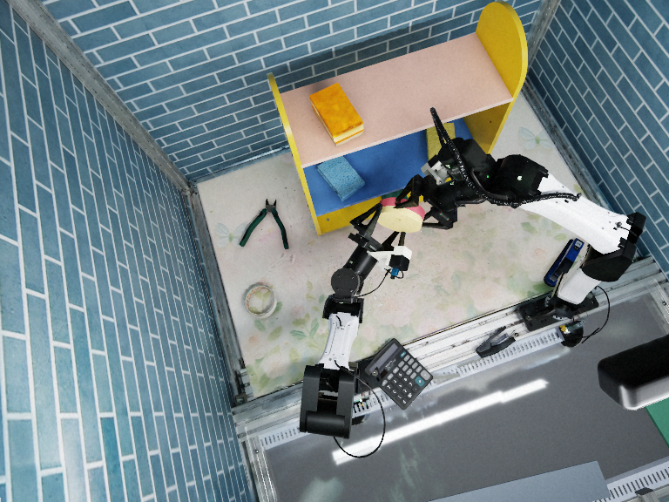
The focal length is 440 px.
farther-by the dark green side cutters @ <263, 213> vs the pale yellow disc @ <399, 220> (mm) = 390
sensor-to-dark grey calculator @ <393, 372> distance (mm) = 1163
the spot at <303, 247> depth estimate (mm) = 1326
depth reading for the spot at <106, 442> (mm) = 606
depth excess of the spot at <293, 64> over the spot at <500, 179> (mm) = 394
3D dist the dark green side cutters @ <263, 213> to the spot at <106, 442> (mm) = 845
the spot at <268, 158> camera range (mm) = 1452
